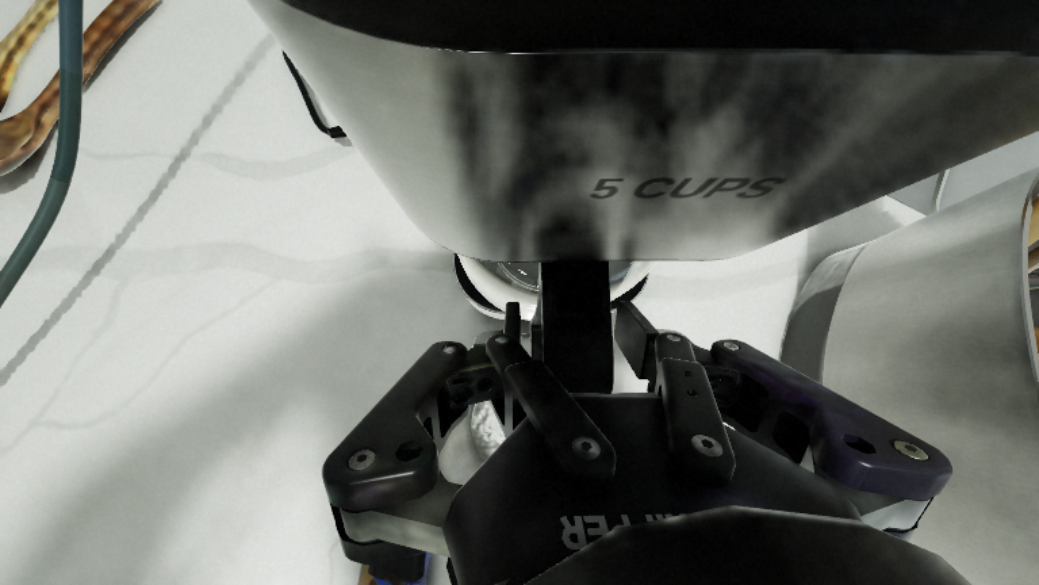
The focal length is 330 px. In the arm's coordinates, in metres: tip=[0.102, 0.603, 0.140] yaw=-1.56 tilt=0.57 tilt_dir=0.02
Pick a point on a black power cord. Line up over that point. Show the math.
Black power cord: pixel (334, 133)
Spot straight below the gripper: (555, 324)
Gap right in the image ≈ -0.174 m
Gap up in the image ≈ 0.162 m
Image right, in the arm's axes = (cos(yaw), sin(yaw)) = (cos(-1.56), sin(-1.56)) = (0.011, -1.000)
Image up, in the arm's axes = (-sin(yaw), cos(yaw)) = (1.000, 0.011)
Move = gap right * image right + gap up * image up = -0.174 * (0.011, -1.000) + 0.162 * (1.000, 0.011) = (0.160, 0.176) m
Goal = tip + move = (0.102, 0.603) + (0.160, 0.176) = (0.262, 0.779) m
Distance to move = sqrt(0.160^2 + 0.176^2) = 0.238 m
Lined up to begin with (within 0.02 m)? 0.238 >= 0.02, so no
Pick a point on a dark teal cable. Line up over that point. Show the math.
Dark teal cable: pixel (71, 77)
Spot straight below the gripper: (555, 324)
Gap right in the image ≈ -0.290 m
Gap up in the image ≈ 0.143 m
Image right, in the arm's axes = (cos(yaw), sin(yaw)) = (cos(-1.56), sin(-1.56)) = (0.011, -1.000)
Image up, in the arm's axes = (-sin(yaw), cos(yaw)) = (1.000, 0.011)
Move = gap right * image right + gap up * image up = -0.290 * (0.011, -1.000) + 0.143 * (1.000, 0.011) = (0.140, 0.292) m
Goal = tip + move = (0.102, 0.603) + (0.140, 0.292) = (0.242, 0.895) m
Distance to move = sqrt(0.140^2 + 0.292^2) = 0.324 m
Lined up to begin with (within 0.02 m)? 0.324 >= 0.02, so no
